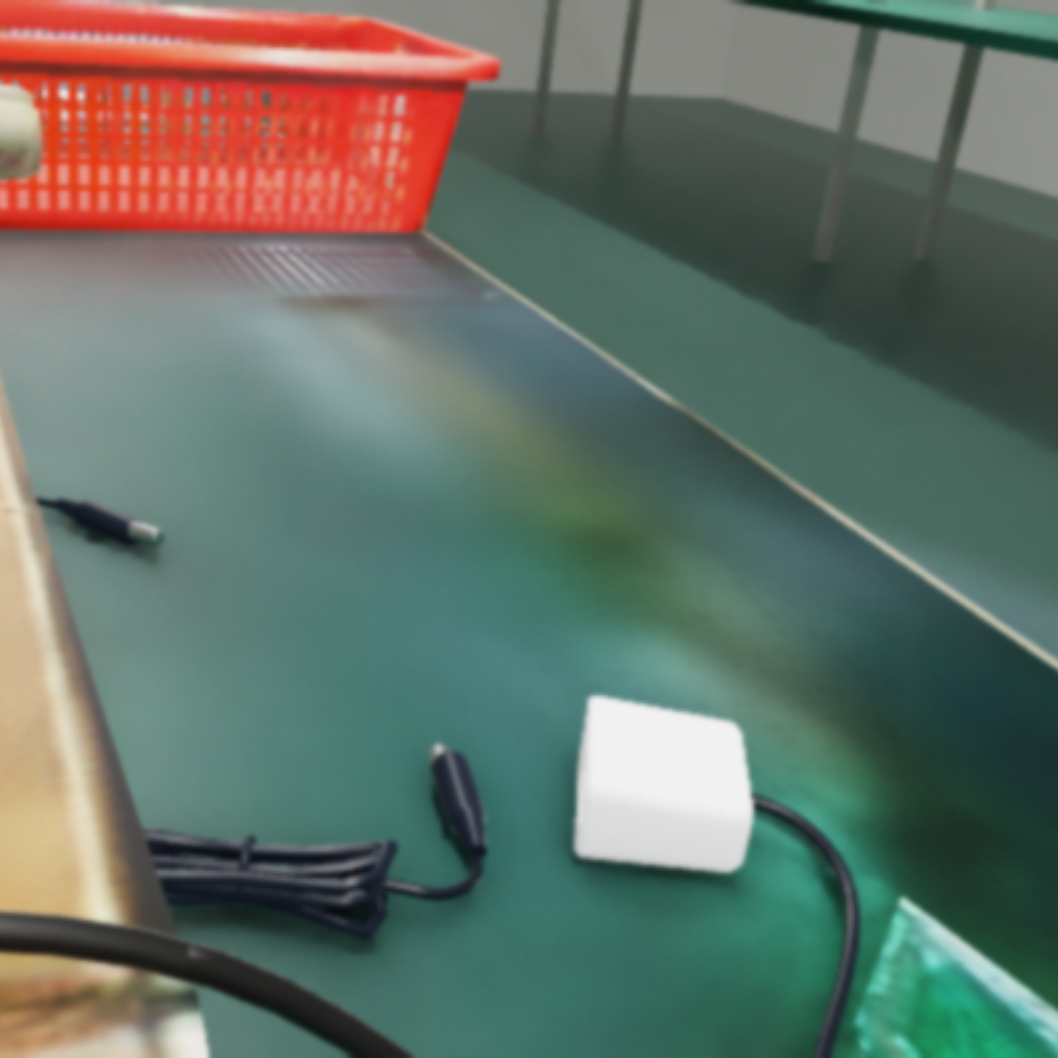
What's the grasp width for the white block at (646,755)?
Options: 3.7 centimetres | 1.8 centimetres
3.7 centimetres
